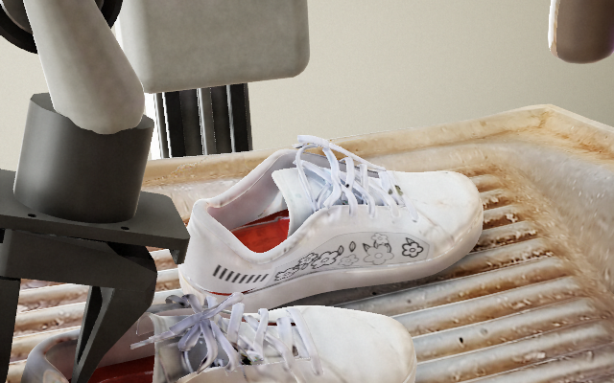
Q: how far between the point at (162, 231) and the white sneaker at pixel (246, 237)
(in cm)
A: 16.8
Q: quick q: the white sneaker at pixel (246, 237) under 28 centimetres from the cam? Yes or no?
A: no
Q: Depth-wise, which is further back, the point at (331, 303) or the point at (348, 377)?
A: point at (331, 303)
Q: What's the z-distance of the point at (162, 231) from the camera in cm?
A: 36.3
Q: Is the point at (157, 241) at a shallower depth than the point at (248, 177)? Yes or no?
A: yes
Q: Compute the depth of the point at (65, 371) in camera coordinates. (in cm)
A: 43.1
Q: Depth to the point at (55, 49), please. (in cm)
A: 31.2
Q: What is the true 3D distance from the point at (348, 377) to the point at (55, 49) in cm?
A: 22.3
